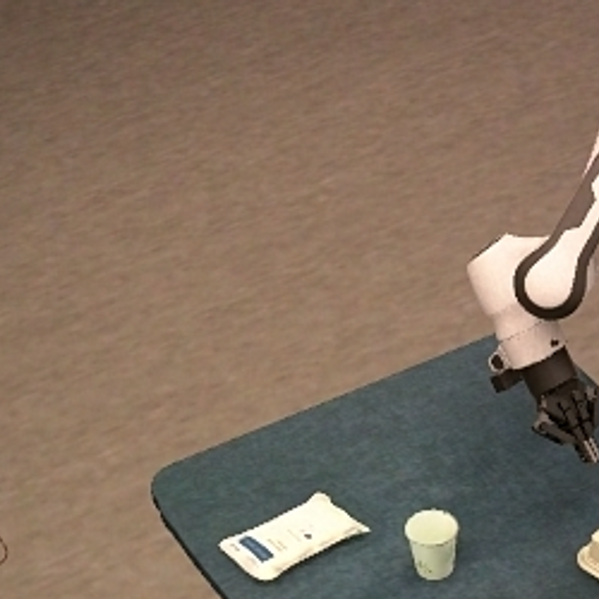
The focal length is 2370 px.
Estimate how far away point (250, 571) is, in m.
3.51
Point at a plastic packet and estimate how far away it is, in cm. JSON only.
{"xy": [252, 547], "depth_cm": 353.7}
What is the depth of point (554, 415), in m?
3.39
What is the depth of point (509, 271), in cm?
334.7
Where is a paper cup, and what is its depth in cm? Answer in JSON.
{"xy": [439, 533], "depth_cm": 347.8}
